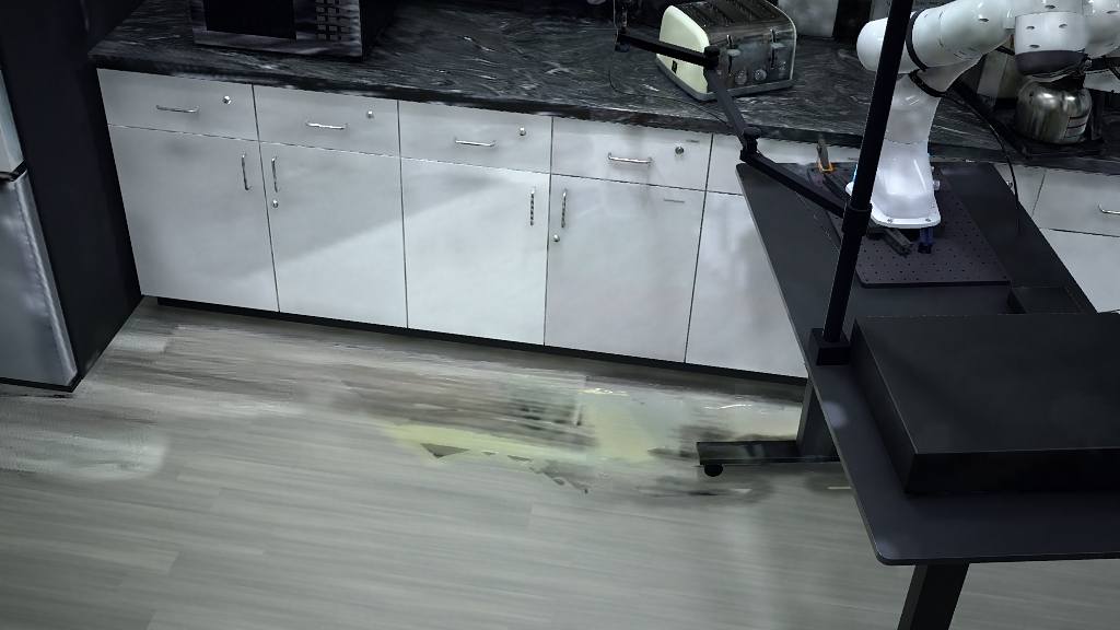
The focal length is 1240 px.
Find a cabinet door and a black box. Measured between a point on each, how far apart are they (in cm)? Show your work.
Cabinet door: pixel (646, 255), depth ≈ 328.5 cm
Black box: pixel (1050, 418), depth ≈ 198.0 cm
Offset in the image plane ≈ 64.1 cm
Depth offset = 328.5 - 198.0 = 130.5 cm
Total distance = sqrt(offset in the image plane^2 + depth offset^2) = sqrt(64.1^2 + 130.5^2) = 145.4 cm
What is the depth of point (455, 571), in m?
2.954
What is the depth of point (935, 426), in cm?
195.6
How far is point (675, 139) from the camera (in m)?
3.073
